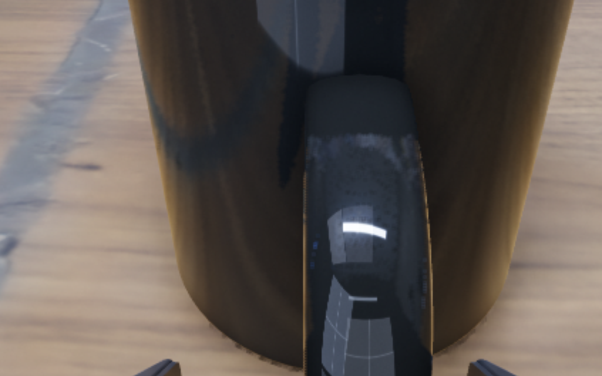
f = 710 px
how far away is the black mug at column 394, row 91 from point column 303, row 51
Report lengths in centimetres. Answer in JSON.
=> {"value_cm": 1.5}
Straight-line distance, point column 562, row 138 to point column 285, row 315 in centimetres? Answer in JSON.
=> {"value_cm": 12.3}
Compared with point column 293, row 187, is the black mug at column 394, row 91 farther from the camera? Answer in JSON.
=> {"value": false}
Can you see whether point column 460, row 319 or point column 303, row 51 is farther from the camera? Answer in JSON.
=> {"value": "point column 460, row 319"}
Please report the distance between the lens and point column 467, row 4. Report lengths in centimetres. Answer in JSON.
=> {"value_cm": 10.4}
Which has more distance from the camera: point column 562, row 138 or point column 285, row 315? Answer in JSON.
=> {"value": "point column 562, row 138"}
